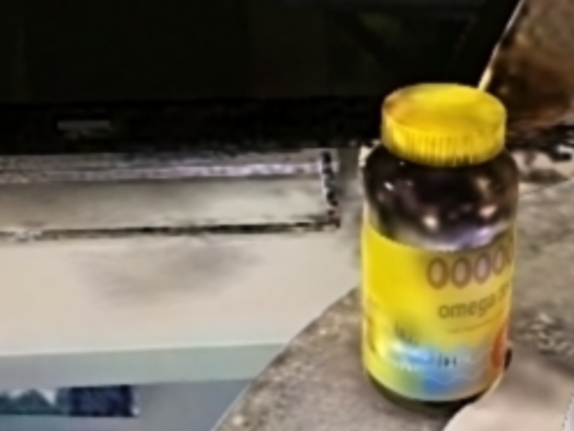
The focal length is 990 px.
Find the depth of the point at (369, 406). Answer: about 525mm
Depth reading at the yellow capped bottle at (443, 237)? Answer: about 457mm
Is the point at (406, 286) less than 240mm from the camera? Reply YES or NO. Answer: NO
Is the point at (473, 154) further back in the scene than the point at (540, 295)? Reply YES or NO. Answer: NO
